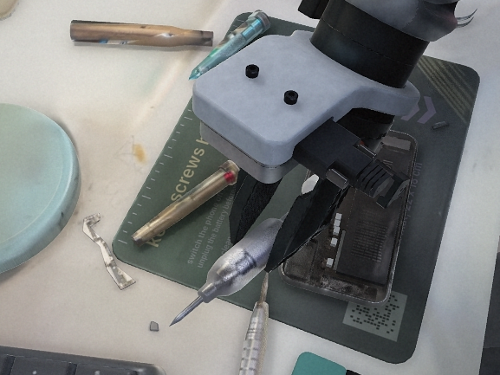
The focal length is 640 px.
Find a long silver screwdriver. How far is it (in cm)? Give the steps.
Location: (254, 370)
Edge pixels: (244, 339), (266, 343)
Span in the image = sqrt((266 - 244)^2 + (343 - 339)^2) = 22 px
Physical span: about 1.3 cm
Depth = focal length * physical span / span in the image = 640 * 1.3 / 22 = 37.8 cm
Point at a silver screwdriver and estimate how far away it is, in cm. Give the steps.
Location: (228, 273)
Edge pixels: (218, 258), (244, 286)
Span in the image = sqrt((244 - 218)^2 + (286 - 258)^2) = 38 px
Physical span: about 2.0 cm
Depth = focal length * physical span / span in the image = 640 * 2.0 / 38 = 33.7 cm
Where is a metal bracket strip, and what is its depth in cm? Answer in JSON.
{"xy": [110, 264], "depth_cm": 42.0}
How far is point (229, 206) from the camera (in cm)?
44.5
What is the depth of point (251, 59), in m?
0.259
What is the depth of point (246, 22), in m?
0.523
